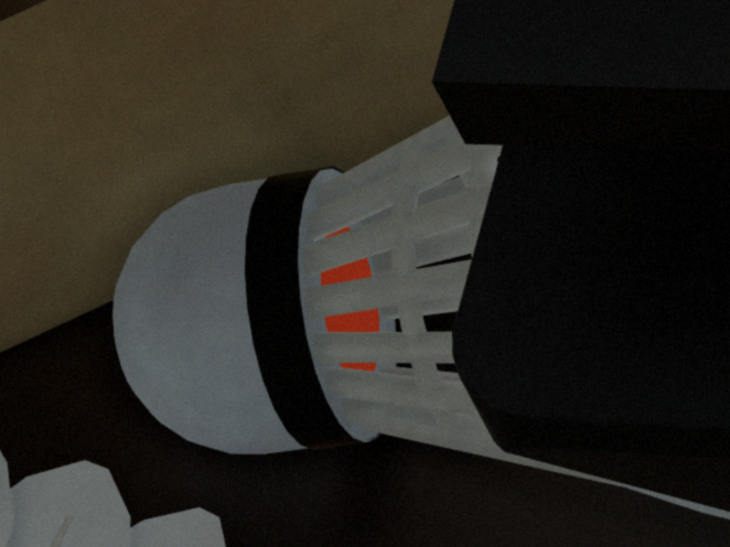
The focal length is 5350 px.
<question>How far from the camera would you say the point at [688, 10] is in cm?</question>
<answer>27.1</answer>
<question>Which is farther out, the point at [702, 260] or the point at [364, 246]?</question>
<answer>point at [364, 246]</answer>
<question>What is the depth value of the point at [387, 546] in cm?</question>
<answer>47.0</answer>
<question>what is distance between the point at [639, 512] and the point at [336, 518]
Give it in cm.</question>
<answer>2.7</answer>
